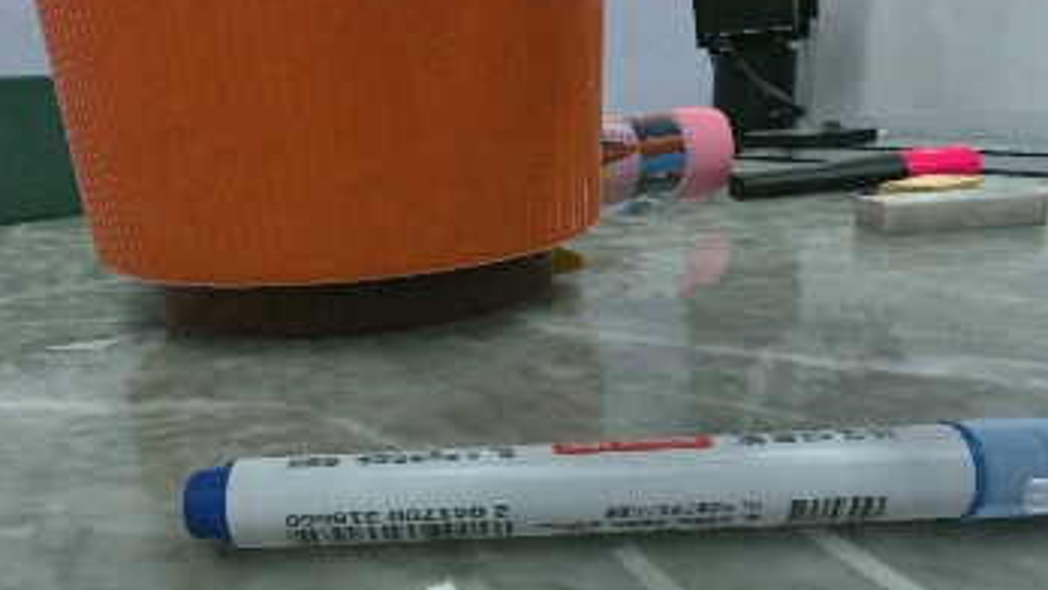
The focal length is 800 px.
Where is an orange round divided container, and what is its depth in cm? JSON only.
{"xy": [326, 97], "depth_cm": 16.1}
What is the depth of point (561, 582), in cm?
9.1
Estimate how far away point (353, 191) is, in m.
0.168
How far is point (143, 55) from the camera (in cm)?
16.4
